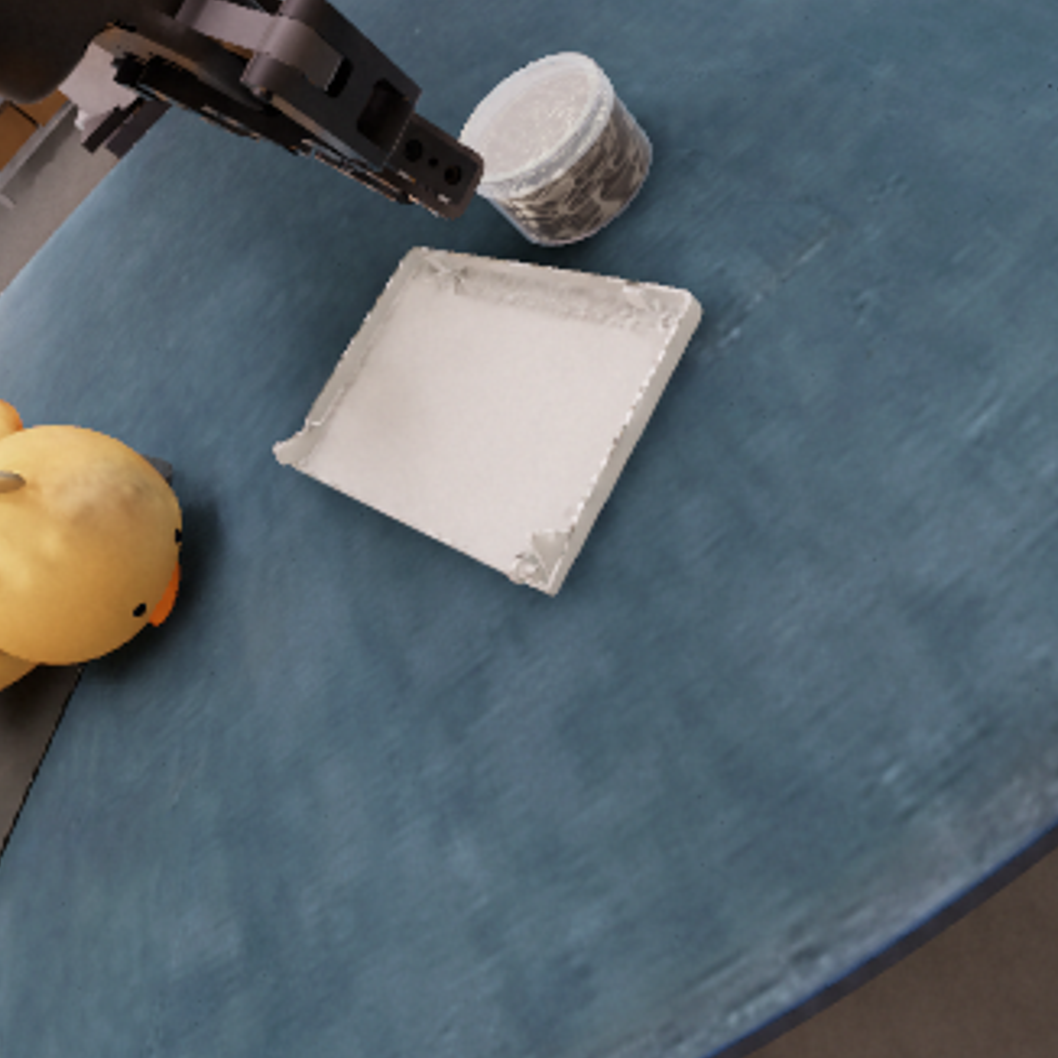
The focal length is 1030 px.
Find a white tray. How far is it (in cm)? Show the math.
Pixel: (491, 436)
Opposite edges: (412, 528), (548, 266)
Size in pixels = sqrt((548 - 412)^2 + (528 - 266)^2) = 295 px
True size: about 9.8 cm
Distance from the camera = focal length * true size / size in pixels = 1030 * 9.8 / 295 = 34.2 cm
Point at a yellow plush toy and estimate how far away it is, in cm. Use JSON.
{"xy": [14, 592], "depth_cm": 33.7}
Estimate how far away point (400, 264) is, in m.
0.397
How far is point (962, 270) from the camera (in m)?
0.253
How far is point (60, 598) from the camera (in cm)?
34.1
